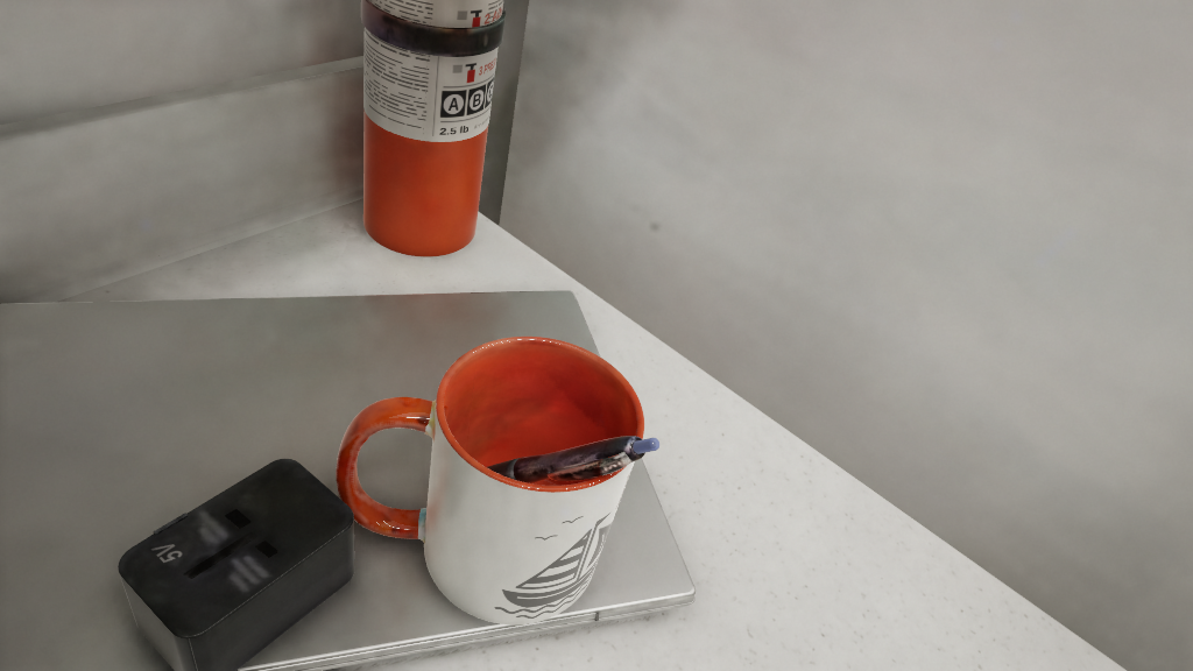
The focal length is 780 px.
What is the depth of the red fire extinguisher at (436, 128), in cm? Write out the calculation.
Physical size ≈ 8.1 cm
Edge pixels: (363, 128), (488, 128)
Size in the image = 488 - 363 = 125 px
Depth = focal length × physical size / size in the image = 780 × 8.1 / 125 = 50.5 cm
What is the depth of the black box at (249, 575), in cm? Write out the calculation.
Physical size ≈ 6.1 cm
Edge pixels: (196, 508), (291, 627)
Size in the image = √((291 - 196)² + (627 - 508)²) = 152 px
Depth = focal length × physical size / size in the image = 780 × 6.1 / 152 = 31.3 cm
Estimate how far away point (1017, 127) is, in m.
0.404
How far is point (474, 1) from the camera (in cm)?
44.6
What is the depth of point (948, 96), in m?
0.419
